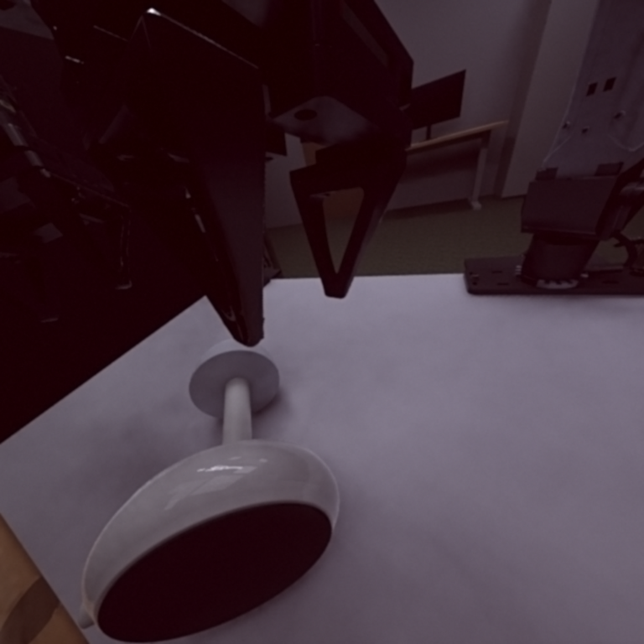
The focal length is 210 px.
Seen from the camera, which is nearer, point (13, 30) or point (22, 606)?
point (22, 606)

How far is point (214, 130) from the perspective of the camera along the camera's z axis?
39 millimetres

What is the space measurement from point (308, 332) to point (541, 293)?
339mm

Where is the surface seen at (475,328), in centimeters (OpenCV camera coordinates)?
(20.2, 0.8, 27.7)

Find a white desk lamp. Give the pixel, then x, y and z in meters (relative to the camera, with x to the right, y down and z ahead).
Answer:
[277, 493], at (-0.020, 0.077, 0.094)

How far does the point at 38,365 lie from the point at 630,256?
1.619 meters

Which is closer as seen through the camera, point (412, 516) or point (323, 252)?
point (323, 252)

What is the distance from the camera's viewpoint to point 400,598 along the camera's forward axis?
4.93 inches

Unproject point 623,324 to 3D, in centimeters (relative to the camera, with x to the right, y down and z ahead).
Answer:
(33.6, 0.3, 23.5)

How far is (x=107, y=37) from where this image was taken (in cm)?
3.8

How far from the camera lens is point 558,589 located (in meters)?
0.116

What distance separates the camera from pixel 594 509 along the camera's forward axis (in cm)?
13.6

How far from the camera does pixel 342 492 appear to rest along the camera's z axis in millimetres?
171

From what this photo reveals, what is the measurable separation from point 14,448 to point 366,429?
0.469m

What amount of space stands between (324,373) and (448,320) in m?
0.191

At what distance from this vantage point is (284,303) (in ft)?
1.448

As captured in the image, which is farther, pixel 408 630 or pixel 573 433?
pixel 573 433

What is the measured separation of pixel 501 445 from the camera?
6.79 inches
